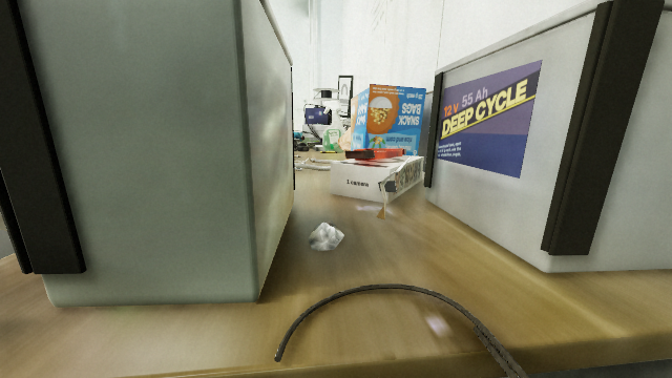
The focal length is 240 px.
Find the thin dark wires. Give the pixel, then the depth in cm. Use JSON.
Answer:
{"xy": [498, 344], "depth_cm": 12.2}

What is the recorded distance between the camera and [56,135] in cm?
12.8

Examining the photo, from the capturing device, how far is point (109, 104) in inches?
4.93

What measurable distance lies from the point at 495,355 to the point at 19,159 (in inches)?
10.43

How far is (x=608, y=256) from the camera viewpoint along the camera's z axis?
0.653 ft

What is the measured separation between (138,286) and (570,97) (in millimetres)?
325

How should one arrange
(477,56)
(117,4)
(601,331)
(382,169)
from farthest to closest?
(382,169) > (477,56) > (601,331) > (117,4)

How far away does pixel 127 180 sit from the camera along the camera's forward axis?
0.444 ft

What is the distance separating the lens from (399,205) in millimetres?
381

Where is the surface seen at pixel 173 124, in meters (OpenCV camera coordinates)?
(-0.087, -0.035, 0.129)

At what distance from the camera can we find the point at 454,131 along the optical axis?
0.323m

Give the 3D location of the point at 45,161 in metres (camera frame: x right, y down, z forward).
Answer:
(-0.154, -0.015, 0.127)

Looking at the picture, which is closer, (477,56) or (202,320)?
(202,320)

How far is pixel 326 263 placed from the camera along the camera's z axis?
0.699 ft

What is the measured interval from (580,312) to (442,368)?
4.22 inches

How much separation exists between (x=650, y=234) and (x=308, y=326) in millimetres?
283

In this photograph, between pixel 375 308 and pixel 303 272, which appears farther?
pixel 303 272

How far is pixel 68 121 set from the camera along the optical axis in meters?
0.126
